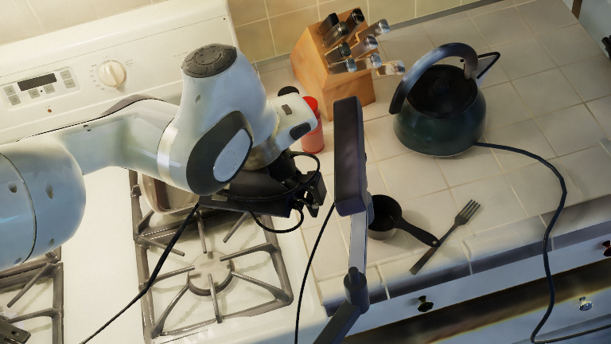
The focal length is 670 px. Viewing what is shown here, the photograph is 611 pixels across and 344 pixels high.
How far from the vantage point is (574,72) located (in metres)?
1.381

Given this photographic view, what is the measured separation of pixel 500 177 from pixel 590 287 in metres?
0.387

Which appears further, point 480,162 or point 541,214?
point 480,162

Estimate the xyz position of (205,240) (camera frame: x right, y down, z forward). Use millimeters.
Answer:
(-190, 130, 1269)

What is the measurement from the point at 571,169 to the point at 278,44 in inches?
26.59

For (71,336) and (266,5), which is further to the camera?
(266,5)

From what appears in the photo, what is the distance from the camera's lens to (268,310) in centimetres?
113.6

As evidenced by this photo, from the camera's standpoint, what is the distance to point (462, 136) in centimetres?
123.9

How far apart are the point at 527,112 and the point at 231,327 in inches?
28.12

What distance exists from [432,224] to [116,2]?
2.453ft

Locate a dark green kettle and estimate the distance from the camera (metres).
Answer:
(436, 96), 1.238 metres

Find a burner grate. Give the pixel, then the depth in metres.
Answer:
[149, 325], 1.151 metres

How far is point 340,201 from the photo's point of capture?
741mm

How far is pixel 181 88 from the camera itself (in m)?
1.329

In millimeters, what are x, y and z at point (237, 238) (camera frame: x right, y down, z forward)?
(-129, 126, 1262)

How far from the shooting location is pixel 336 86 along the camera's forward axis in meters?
1.334

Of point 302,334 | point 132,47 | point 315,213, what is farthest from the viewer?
point 132,47

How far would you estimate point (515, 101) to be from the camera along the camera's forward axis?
1.351 meters

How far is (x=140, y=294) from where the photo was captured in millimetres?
935

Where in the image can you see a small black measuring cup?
(383, 220)
